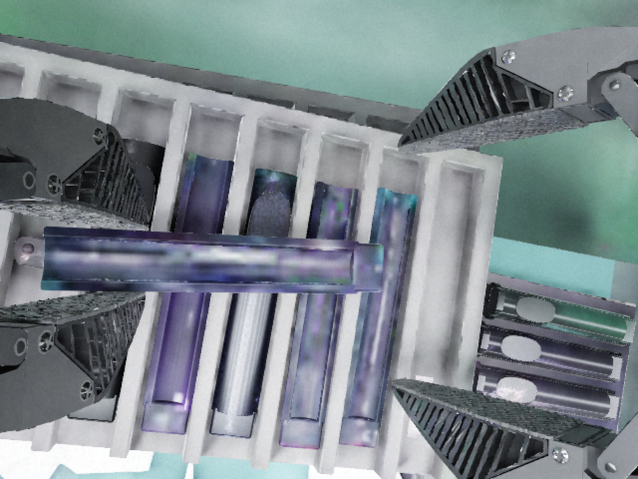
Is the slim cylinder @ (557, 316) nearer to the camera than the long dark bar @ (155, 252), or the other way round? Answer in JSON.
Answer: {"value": "long dark bar"}
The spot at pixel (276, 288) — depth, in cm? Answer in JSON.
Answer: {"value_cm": 21.3}
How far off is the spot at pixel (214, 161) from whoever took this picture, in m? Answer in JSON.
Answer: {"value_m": 0.261}
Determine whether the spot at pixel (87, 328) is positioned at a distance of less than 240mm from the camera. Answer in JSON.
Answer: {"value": true}
